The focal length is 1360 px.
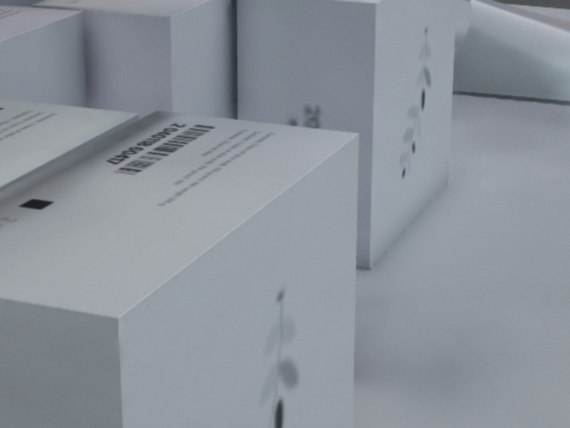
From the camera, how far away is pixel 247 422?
0.24 metres

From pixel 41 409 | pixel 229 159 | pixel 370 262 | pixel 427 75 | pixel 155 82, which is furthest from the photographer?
pixel 427 75

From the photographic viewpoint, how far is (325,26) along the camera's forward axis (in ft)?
1.40

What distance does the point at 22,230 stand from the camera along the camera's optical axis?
0.22 meters

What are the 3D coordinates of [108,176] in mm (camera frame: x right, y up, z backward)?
(-33, 7, -252)

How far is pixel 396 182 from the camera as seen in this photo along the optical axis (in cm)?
46.4

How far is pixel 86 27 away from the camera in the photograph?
40.6 cm

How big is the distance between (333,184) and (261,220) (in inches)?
1.43

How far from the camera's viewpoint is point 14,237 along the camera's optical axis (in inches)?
8.70

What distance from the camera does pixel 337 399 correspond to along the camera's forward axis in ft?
0.95

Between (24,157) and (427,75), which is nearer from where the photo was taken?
(24,157)

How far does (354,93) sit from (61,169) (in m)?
0.19

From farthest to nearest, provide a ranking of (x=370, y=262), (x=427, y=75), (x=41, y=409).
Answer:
(x=427, y=75) → (x=370, y=262) → (x=41, y=409)

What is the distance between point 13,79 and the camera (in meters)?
0.37

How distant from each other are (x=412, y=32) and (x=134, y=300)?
281mm

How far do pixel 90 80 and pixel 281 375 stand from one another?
181 millimetres

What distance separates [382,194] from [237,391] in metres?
0.22

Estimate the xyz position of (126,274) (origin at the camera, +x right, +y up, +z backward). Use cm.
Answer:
(-2.4, -0.9, -20.6)

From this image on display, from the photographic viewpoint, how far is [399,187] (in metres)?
0.47

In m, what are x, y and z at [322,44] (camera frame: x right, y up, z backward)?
(0.012, 0.053, -0.428)

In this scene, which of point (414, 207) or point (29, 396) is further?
point (414, 207)
